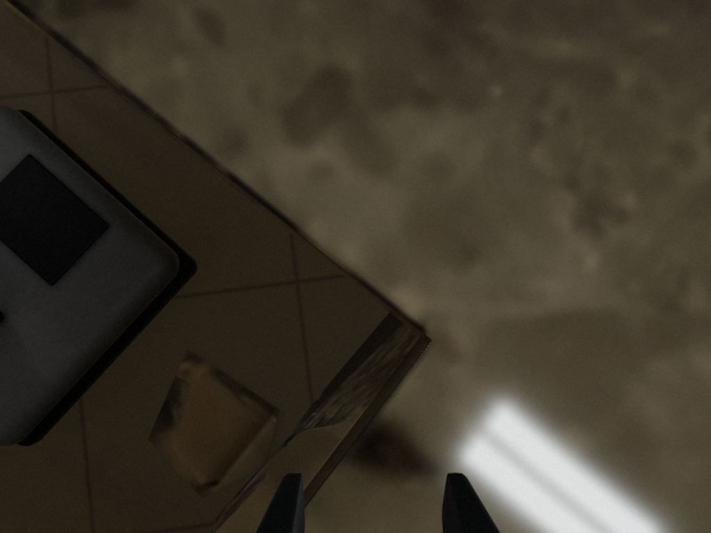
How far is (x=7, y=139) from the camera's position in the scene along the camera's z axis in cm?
104.4

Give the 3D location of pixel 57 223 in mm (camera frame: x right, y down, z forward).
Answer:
(-538, -77, 1029)

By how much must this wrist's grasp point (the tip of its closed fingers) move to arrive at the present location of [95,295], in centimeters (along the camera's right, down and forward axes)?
(-47.4, 0.9, 91.5)

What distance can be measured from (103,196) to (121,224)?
0.067 metres

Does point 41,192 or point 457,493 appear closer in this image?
point 457,493

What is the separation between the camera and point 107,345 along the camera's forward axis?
1060mm

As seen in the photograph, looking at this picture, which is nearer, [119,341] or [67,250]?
[67,250]

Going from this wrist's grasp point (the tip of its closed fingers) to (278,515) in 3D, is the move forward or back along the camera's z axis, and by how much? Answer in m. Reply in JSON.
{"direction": "back", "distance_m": 0.017}

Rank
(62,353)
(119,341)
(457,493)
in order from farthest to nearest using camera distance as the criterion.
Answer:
(119,341) → (62,353) → (457,493)

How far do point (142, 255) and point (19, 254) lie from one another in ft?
0.711

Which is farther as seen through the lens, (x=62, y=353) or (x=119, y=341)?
(x=119, y=341)

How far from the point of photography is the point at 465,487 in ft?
0.339

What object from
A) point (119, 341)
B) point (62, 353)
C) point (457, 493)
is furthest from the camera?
point (119, 341)

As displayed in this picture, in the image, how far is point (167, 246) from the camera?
1075 millimetres

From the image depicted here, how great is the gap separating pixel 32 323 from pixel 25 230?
6.67 inches

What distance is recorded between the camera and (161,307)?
114.7 cm

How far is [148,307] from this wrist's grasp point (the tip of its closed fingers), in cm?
108.6

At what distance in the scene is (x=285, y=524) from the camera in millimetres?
94

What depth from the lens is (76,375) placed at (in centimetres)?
104.2

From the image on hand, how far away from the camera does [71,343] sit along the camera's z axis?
102.1 cm

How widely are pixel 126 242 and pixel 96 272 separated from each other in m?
0.075

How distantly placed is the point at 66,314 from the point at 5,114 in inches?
15.37

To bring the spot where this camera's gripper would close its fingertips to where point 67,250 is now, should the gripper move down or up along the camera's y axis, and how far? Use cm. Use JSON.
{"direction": "up", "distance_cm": 7.3}

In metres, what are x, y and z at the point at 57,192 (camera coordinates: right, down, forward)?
(-0.542, -0.134, 1.033)

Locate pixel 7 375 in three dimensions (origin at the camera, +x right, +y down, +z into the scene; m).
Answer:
(-0.620, 0.193, 1.012)

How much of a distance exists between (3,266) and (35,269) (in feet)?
0.204

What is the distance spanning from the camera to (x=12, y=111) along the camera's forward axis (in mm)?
1070
